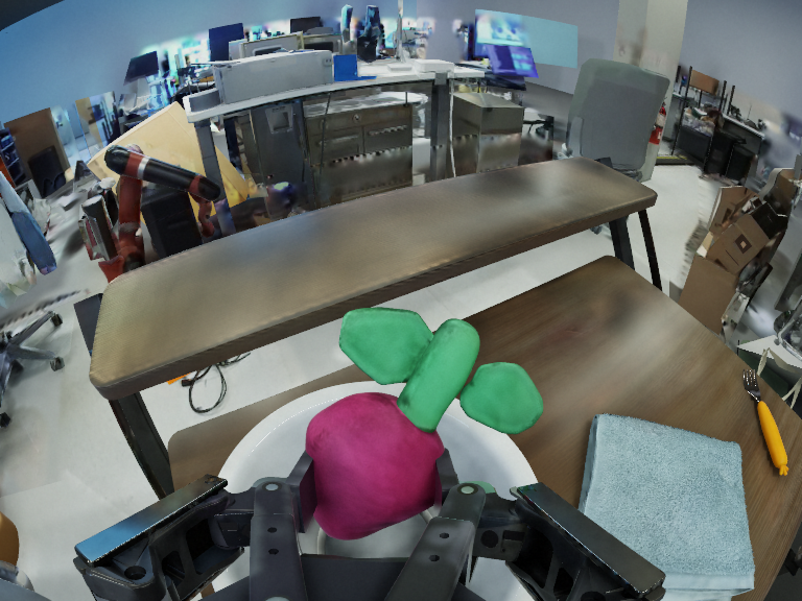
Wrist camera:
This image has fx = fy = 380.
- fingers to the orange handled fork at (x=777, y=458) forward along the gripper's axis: 7.3 cm
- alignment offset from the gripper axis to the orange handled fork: 40.8 cm to the right and 9.6 cm down
